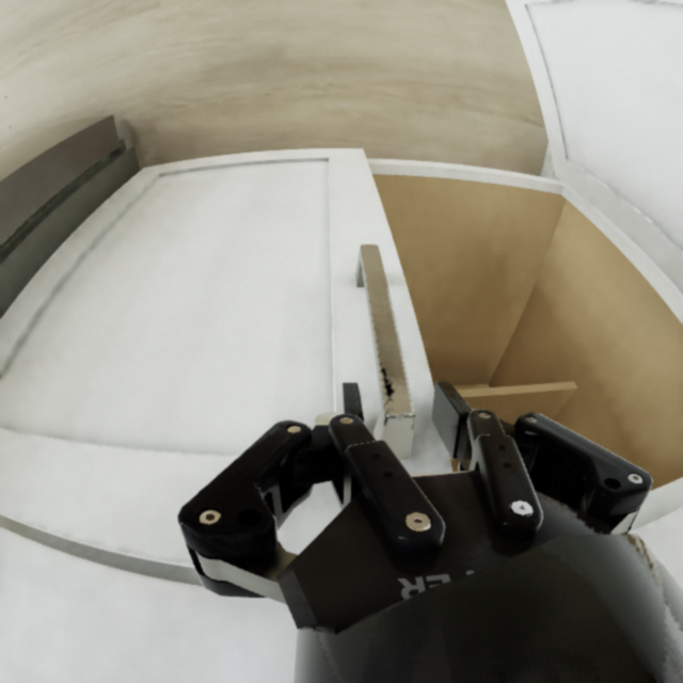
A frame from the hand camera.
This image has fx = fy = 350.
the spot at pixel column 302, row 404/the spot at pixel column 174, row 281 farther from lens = The spot at pixel column 174, row 281.
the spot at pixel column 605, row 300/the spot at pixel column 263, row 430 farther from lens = The spot at pixel column 605, row 300.
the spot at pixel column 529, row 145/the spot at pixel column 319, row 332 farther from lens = The spot at pixel column 529, row 145.
